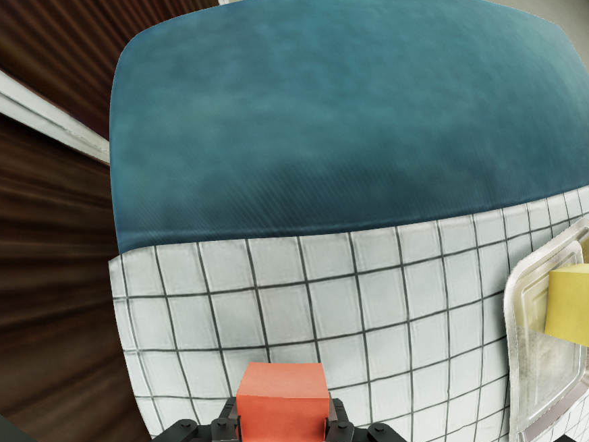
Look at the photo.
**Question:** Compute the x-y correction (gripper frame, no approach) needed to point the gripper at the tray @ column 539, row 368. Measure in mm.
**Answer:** Right: 276 millimetres, down: 42 millimetres.

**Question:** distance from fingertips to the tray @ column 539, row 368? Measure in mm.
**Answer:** 282 millimetres.

